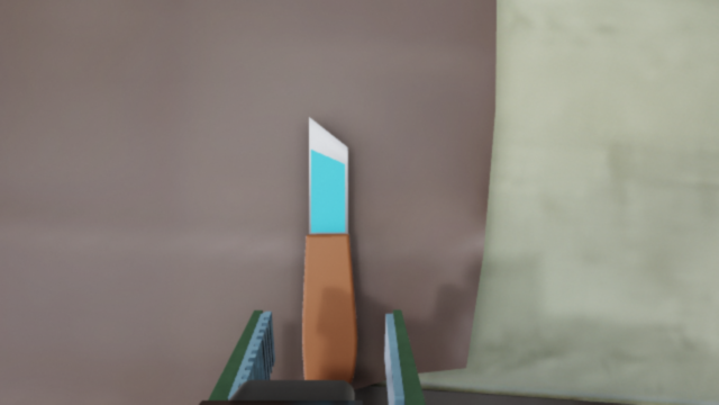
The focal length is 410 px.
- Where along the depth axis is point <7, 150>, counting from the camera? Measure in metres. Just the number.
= 0.224
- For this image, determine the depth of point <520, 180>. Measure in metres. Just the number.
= 0.230
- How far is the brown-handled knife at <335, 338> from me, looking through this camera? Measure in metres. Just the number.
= 0.214
